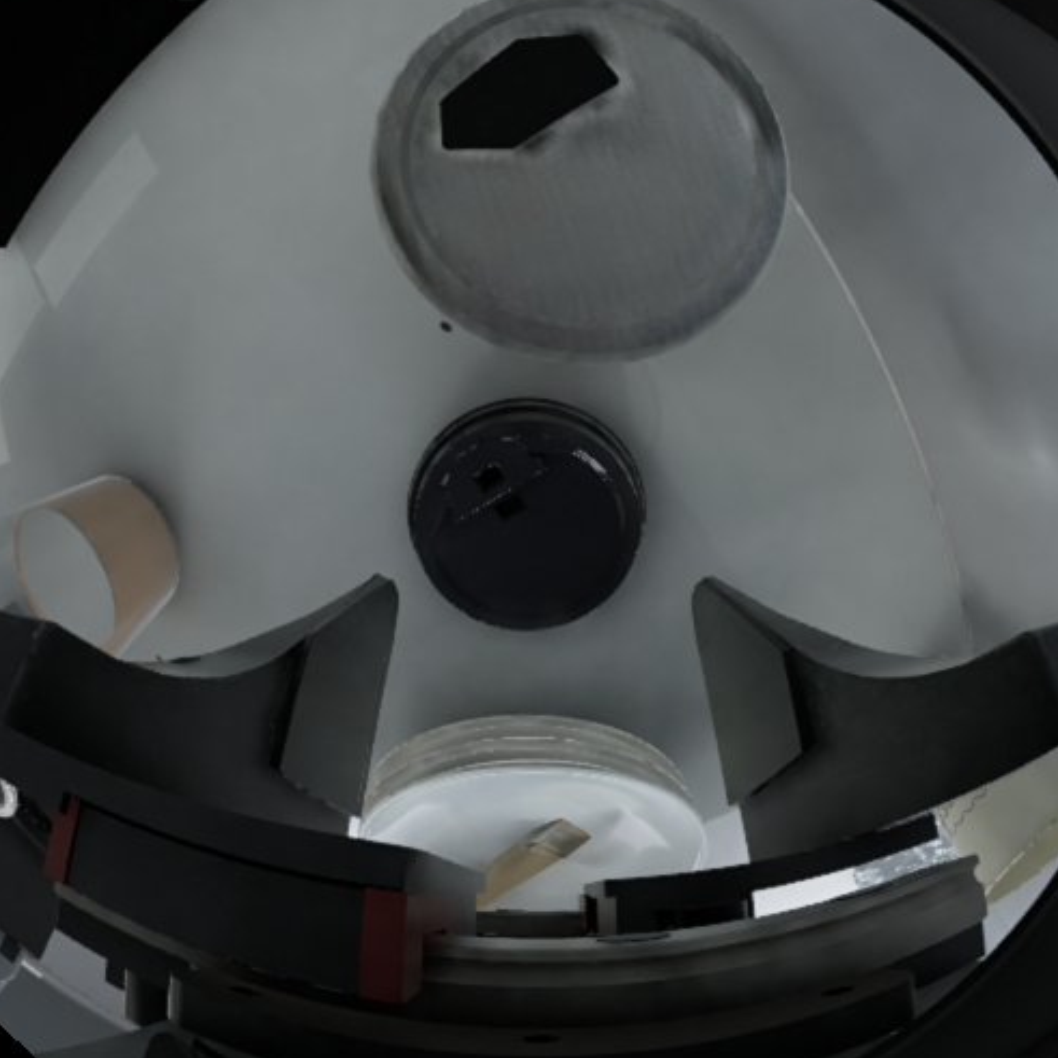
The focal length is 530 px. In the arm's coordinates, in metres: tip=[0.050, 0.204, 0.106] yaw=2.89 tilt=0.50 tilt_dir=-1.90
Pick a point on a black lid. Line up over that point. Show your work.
Black lid: pixel (509, 537)
Spot straight below the gripper: (537, 519)
Gap right in the picture ≈ -0.010 m
Gap up in the picture ≈ -0.007 m
Picture right, in the arm's axes = (cos(yaw), sin(yaw)) = (cos(2.89), sin(2.89)) = (-0.969, 0.249)
Picture up, in the arm's axes = (-sin(yaw), cos(yaw)) = (-0.249, -0.969)
Move = gap right × picture right + gap up × picture up = -0.010 × (-0.969, 0.249) + (-0.007) × (-0.249, -0.969) = (0.011, 0.004) m
Target = tip + move = (0.050, 0.204) + (0.011, 0.004) = (0.061, 0.208) m
Distance to move = √(0.011² + 0.004²) = 0.012 m
Lined up to begin with (within 0.02 m)? 0.012 < 0.02, so yes
